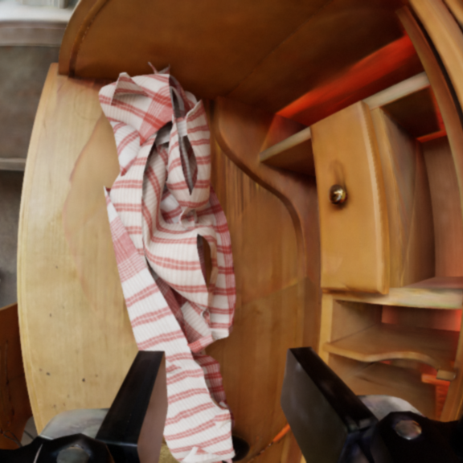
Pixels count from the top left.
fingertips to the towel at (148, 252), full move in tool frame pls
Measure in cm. 6.2 cm left, 1.5 cm up, 21.5 cm forward
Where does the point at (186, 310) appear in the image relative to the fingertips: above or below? above
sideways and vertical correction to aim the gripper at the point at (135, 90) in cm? 8.1 cm left, 20.1 cm up
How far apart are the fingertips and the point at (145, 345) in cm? roughly 25.3 cm
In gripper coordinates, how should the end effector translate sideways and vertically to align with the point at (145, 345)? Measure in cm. 7.1 cm left, 9.7 cm down
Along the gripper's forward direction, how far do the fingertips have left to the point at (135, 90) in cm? roughly 21.2 cm
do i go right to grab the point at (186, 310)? no
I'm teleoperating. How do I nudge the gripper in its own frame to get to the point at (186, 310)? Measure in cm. 2.3 cm left, 6.2 cm down, 25.3 cm forward
